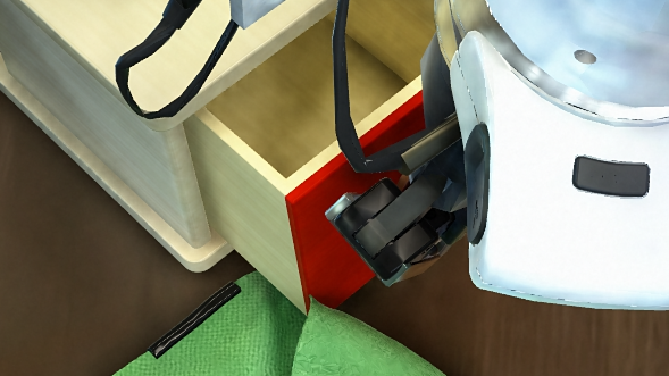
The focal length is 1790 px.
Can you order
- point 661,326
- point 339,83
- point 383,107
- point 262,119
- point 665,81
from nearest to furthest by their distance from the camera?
point 665,81, point 339,83, point 383,107, point 661,326, point 262,119

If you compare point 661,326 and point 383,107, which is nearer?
point 383,107

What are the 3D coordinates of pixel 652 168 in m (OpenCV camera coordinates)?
(0.084, -0.005, 0.474)

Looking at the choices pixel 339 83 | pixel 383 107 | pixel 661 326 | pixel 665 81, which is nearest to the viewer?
pixel 665 81

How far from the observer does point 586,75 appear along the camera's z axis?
45.3 centimetres

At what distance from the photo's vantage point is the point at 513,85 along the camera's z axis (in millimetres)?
471

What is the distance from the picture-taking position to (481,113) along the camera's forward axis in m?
0.480

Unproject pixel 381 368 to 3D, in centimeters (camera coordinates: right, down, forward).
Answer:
(1.8, 6.9, 68.7)

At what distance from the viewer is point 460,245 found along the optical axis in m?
0.743

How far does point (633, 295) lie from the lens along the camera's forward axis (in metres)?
0.474

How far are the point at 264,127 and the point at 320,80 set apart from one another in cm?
3.4

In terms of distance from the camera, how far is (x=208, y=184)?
0.707 metres

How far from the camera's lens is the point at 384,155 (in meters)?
0.508

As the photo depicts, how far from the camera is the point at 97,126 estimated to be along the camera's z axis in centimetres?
73.6

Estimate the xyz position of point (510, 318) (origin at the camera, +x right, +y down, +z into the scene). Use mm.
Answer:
(71, 53, 722)

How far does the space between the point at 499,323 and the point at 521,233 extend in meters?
0.257

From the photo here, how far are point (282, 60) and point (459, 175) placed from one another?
0.238 m

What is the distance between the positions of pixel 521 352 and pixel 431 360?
0.036 metres

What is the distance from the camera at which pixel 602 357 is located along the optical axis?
710 mm

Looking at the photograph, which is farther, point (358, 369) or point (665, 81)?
point (358, 369)

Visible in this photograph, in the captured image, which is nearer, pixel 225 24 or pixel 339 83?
pixel 339 83

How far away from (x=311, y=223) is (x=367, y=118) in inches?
1.72

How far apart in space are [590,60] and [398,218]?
14.2cm
